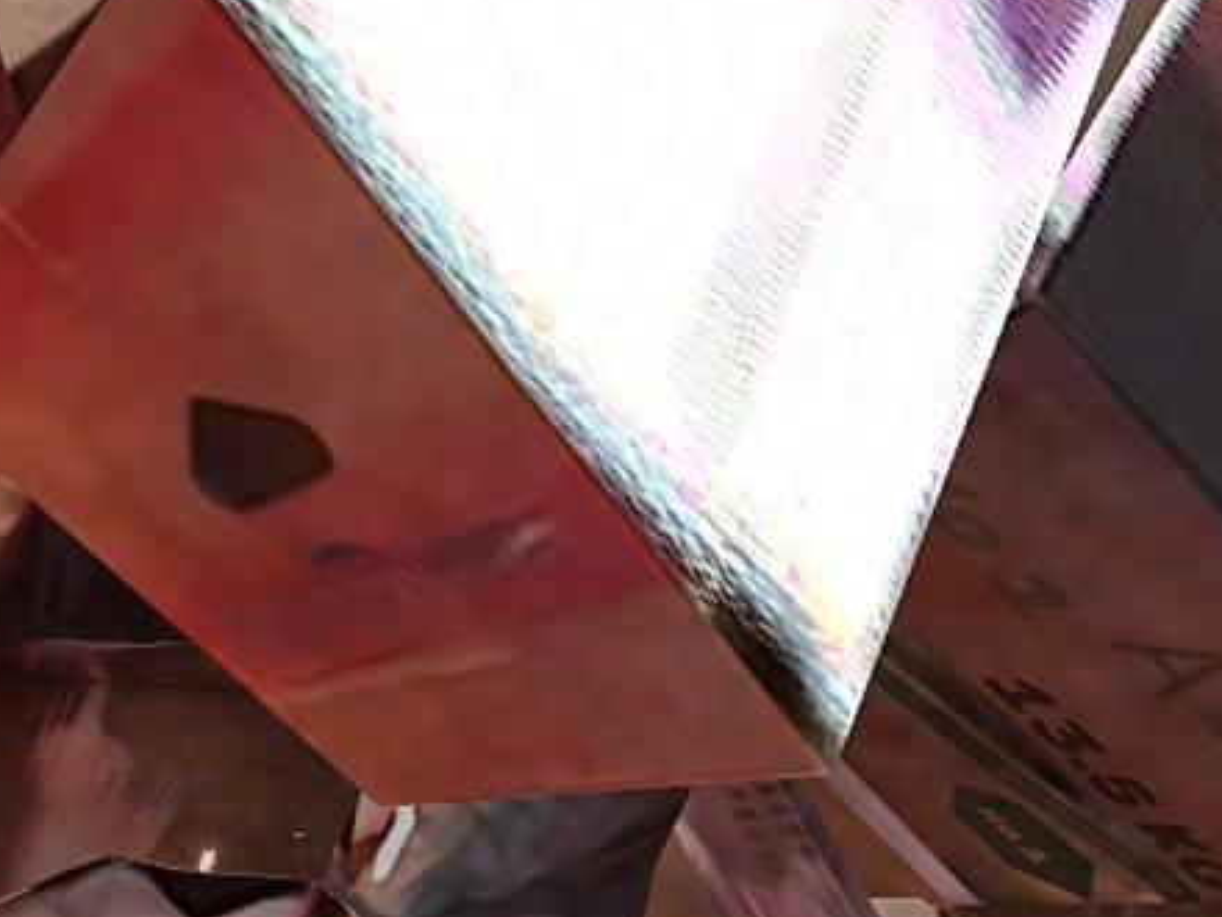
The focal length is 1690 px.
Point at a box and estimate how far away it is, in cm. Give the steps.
Position in the image: (601, 434)
Edge pixels: (91, 19), (988, 360)
Size in the image = √((988 - 91)² + (360 - 19)²) = 960 px
Actual size ≈ 28.6 cm
Depth = focal length · actual size / size in the image = 1690 · 28.6 / 960 = 50.3 cm
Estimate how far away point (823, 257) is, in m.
0.52
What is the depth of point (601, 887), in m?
0.94
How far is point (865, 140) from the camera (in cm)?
53.7
